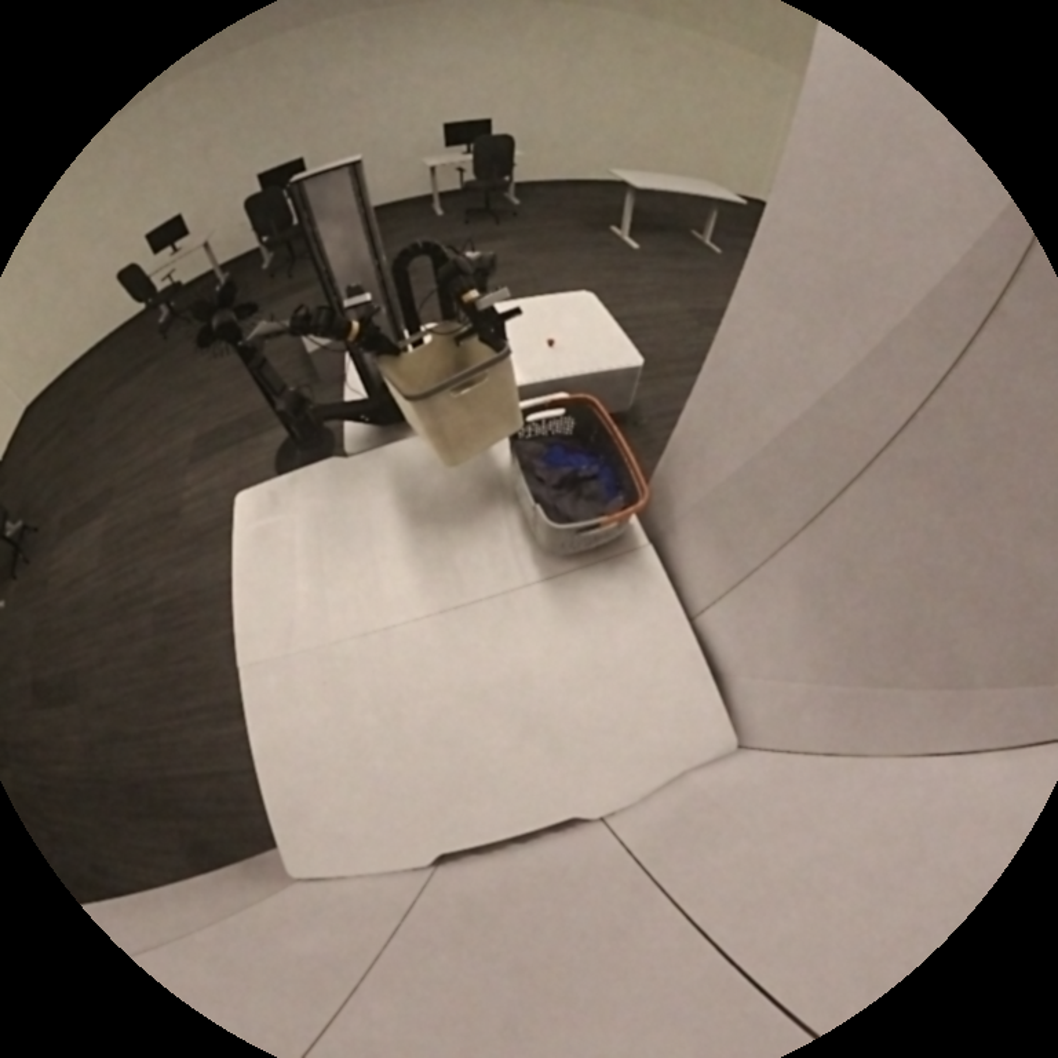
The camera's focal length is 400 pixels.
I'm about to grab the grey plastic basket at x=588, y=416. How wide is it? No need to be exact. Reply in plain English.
It's about 31 cm across.

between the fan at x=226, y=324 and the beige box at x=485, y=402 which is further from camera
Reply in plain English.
That would be the fan.

